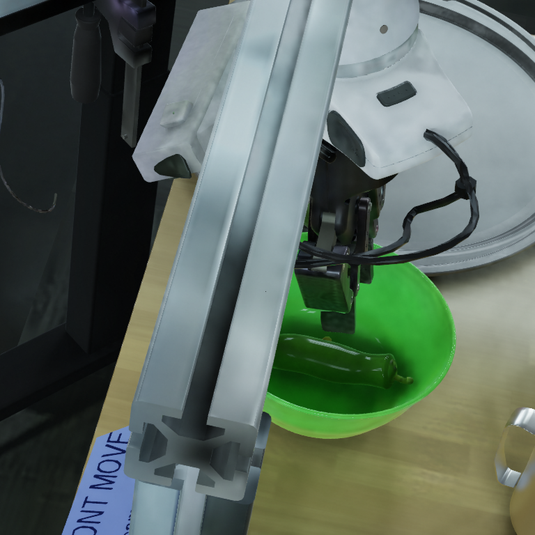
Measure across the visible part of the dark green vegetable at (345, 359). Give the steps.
Actual span ~ 2.5 cm
Endpoints: (340, 383), (348, 346)
Apparent span = sqrt((348 - 340)**2 + (383 - 346)**2) = 38 px
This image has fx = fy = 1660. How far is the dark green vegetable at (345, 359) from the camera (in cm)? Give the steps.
Distance from the camera = focal length * actual span / apparent span = 1660 * 2.5 / 38 = 109.2 cm
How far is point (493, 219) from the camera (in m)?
1.246
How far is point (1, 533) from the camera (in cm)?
189.3
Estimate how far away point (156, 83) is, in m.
1.730
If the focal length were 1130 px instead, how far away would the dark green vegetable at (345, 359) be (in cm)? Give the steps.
Distance from the camera = focal length * actual span / apparent span = 1130 * 2.5 / 38 = 74.3 cm
